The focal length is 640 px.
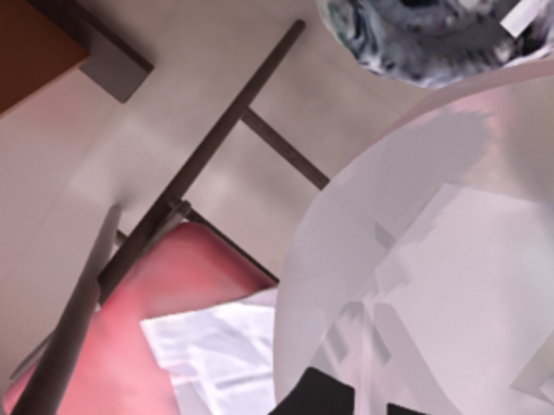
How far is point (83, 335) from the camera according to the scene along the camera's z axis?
1.504ft

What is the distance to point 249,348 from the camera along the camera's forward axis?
0.642 metres

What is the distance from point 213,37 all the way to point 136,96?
159 millimetres

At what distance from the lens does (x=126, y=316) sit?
655mm

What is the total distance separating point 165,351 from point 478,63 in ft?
1.450

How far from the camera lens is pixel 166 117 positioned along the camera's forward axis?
1019 mm

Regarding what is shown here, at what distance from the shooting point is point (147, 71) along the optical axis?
3.135 ft

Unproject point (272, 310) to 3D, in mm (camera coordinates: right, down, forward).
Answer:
(-3, 97, 616)

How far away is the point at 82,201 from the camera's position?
1.119m

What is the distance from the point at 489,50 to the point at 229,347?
416 mm

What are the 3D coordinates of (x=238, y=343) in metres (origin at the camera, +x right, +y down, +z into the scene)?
(-0.036, 0.132, 0.640)

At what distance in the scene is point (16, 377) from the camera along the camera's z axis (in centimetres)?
73.3

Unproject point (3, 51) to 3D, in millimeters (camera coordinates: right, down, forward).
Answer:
(-335, -194, 818)

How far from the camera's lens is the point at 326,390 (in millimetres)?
81

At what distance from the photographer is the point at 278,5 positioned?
908mm

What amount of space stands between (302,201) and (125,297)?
46.4 cm

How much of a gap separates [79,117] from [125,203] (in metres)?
0.162

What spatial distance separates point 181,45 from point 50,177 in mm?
334
